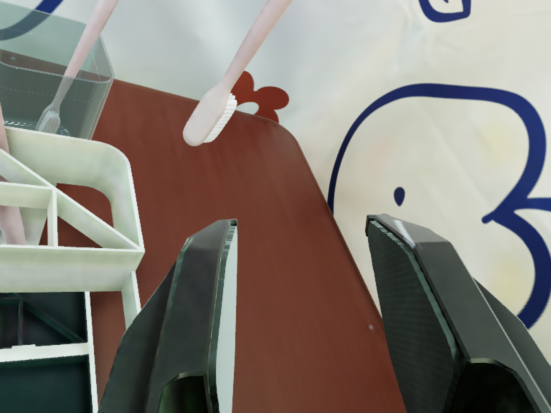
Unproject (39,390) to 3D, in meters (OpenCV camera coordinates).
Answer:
(-0.125, 0.097, 0.234)

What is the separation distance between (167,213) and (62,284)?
0.182 meters

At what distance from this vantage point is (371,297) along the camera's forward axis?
17.23 inches

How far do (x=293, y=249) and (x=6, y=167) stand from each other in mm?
273

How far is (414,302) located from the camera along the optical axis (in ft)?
0.244

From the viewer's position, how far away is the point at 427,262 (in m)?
0.073

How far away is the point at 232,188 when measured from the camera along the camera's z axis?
0.446 m

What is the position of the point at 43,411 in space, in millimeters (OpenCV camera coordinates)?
(-120, 106, 229)

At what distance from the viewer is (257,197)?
1.496 feet

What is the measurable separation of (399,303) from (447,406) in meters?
0.022

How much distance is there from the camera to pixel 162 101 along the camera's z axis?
1.604ft

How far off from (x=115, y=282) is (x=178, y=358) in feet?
0.554

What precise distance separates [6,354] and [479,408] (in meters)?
0.244

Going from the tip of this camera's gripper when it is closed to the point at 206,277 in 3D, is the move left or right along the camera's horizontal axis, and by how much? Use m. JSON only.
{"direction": "left", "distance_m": 0.018}

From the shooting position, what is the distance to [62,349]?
9.69 inches

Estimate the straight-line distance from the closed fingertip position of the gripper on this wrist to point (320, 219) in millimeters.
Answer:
377

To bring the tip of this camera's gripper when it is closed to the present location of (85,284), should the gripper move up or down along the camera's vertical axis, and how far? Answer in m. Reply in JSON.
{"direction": "down", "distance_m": 0.031}

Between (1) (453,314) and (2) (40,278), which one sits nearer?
(1) (453,314)

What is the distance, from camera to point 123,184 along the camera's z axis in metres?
0.235

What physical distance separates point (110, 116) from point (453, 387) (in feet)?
1.400

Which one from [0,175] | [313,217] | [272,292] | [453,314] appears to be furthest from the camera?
[313,217]

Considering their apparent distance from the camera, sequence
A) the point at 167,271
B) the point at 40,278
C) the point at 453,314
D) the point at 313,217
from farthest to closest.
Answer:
the point at 313,217 > the point at 167,271 > the point at 40,278 > the point at 453,314

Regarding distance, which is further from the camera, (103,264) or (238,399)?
(238,399)

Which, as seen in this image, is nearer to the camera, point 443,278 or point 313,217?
point 443,278

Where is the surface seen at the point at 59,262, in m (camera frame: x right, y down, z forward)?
(-0.092, 0.024, 0.189)

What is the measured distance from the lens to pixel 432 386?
67 mm

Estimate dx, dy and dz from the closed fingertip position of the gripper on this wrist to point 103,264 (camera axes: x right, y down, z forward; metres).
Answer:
(-0.084, 0.020, 0.089)
